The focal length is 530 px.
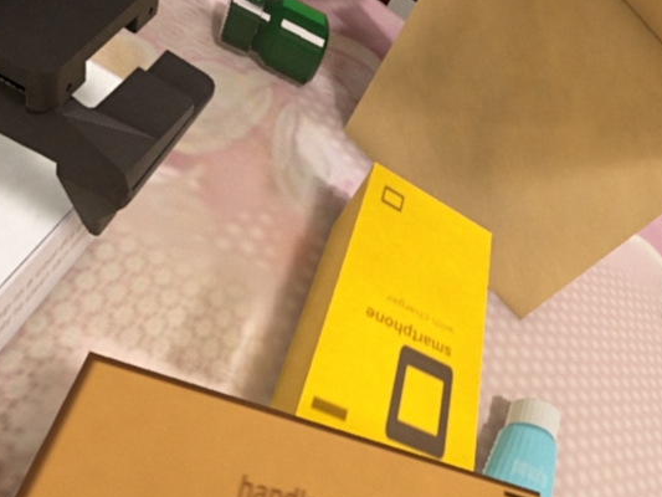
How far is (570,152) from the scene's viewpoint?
32.1 centimetres

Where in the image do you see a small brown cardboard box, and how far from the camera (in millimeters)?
(138, 492), 133 millimeters

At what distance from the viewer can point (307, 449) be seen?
0.510 ft

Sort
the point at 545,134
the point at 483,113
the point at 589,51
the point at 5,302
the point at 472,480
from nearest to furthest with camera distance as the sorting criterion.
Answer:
the point at 472,480
the point at 5,302
the point at 589,51
the point at 545,134
the point at 483,113

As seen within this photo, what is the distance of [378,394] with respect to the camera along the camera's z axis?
22.2cm

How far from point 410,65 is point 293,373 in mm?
229

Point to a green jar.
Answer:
(296, 47)

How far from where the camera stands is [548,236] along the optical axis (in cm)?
34.9

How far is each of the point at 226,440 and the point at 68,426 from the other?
0.037m

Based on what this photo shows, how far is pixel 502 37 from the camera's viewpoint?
12.90 inches

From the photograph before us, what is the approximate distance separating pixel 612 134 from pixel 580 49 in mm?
50

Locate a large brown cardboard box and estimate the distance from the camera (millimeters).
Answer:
[559,36], 306 millimeters

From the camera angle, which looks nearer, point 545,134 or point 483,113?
point 545,134

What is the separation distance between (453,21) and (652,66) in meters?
0.121

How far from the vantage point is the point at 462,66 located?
35.0 centimetres

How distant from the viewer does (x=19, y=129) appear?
0.174 metres

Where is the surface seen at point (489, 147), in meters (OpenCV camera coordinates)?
(0.111, -0.065, 0.356)

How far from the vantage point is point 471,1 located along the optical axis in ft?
1.094

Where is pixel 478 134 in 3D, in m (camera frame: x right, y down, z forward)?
(0.104, -0.072, 0.358)

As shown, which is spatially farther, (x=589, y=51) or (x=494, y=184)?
(x=494, y=184)
